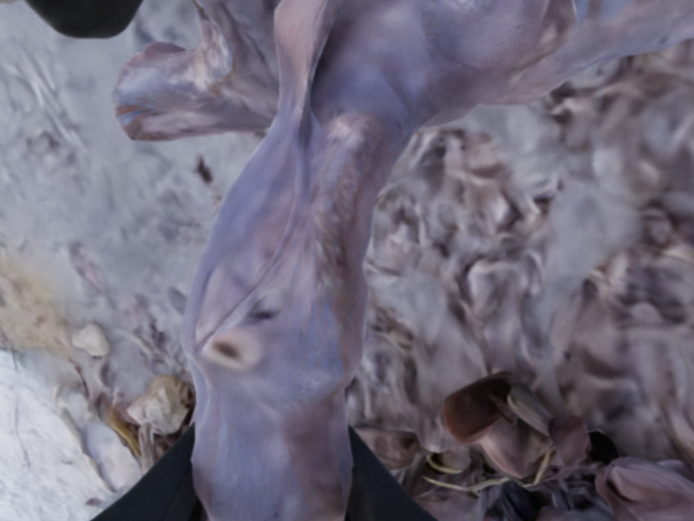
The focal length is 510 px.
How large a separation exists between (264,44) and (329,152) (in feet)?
0.32

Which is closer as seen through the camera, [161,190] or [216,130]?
[216,130]

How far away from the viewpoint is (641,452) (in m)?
0.33

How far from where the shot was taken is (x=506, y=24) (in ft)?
0.31

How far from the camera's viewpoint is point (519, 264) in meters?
0.37

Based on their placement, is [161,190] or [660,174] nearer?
[660,174]

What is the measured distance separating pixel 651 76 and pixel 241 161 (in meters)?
0.28

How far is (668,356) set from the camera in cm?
32.3

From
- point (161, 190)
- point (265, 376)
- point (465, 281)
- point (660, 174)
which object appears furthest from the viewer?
point (161, 190)

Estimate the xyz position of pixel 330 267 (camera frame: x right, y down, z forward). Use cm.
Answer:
(-0.3, 0.1, 7.1)

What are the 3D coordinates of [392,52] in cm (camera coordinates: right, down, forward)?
(0.7, -3.6, 9.2)

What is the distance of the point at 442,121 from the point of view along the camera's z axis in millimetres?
108

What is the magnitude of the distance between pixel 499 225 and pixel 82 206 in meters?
0.37

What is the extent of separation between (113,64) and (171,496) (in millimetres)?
421

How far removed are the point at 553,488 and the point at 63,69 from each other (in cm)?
50.9

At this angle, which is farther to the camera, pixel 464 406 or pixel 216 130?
pixel 464 406

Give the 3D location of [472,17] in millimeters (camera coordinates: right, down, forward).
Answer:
(20, -41, 92)

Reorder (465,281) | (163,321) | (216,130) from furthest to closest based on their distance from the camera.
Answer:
(163,321) → (465,281) → (216,130)

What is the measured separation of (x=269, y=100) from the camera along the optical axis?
6.96 inches

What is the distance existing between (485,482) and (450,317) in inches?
4.73

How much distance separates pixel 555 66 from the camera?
0.19m

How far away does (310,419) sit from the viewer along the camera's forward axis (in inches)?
3.13

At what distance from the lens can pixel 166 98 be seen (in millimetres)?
181
